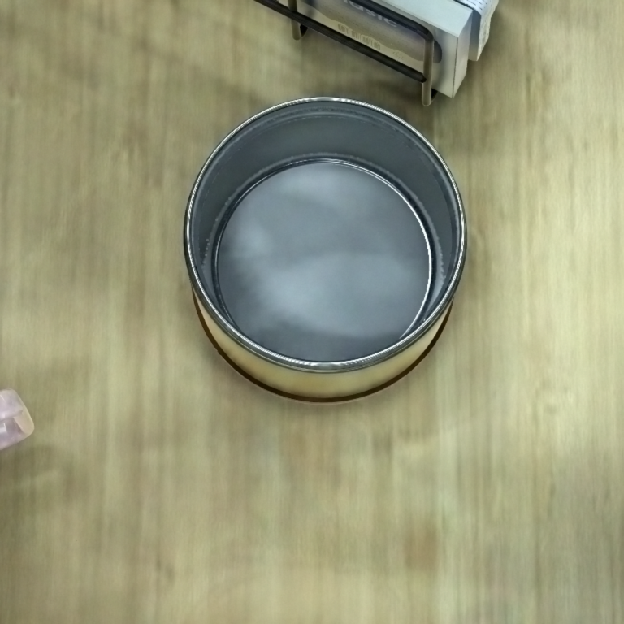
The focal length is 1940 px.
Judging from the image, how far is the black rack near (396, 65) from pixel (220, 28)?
~100 mm.

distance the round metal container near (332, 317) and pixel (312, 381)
~48 mm.

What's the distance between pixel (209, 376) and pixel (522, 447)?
~141 mm.

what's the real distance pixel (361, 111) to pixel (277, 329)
~103 mm.

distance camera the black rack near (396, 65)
~834 mm.

